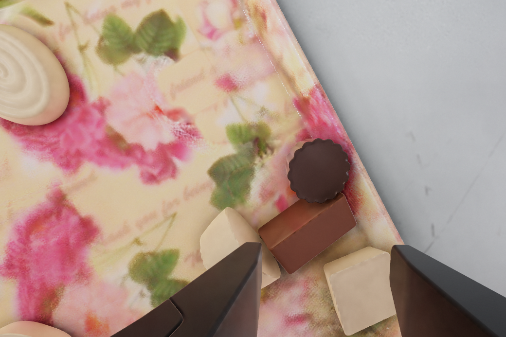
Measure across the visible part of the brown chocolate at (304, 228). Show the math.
Real span: about 3.4 cm
Endpoints: (272, 253), (345, 198)
Span in pixels = sqrt((345 - 272)^2 + (253 - 198)^2) = 91 px
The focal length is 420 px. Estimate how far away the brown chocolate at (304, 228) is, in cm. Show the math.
Depth = focal length * real span / span in pixels = 420 * 3.4 / 91 = 15.7 cm
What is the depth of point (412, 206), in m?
0.197
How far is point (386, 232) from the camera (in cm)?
17.5
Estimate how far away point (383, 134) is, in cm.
19.3
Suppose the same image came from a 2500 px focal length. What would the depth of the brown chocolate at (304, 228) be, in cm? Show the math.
Depth = focal length * real span / span in pixels = 2500 * 3.4 / 91 = 93.4 cm
